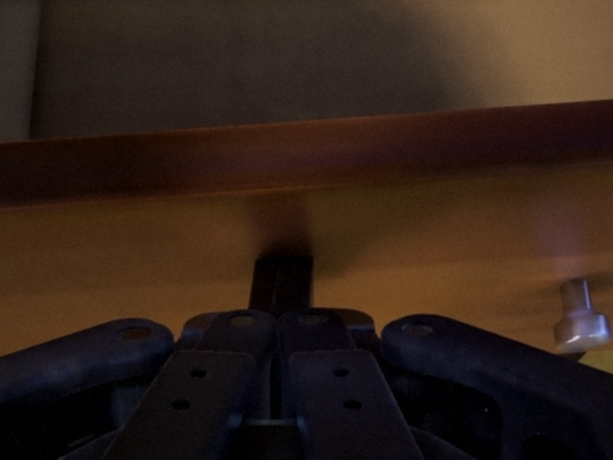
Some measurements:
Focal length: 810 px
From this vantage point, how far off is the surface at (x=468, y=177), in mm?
152 millimetres
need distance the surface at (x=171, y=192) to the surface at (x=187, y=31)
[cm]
15.9 centimetres
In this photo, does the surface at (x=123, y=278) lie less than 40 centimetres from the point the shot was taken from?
Yes
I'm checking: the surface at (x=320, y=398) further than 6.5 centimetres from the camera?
Yes
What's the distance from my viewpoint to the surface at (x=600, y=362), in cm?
125.5 centimetres
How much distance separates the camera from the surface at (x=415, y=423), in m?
0.128 metres
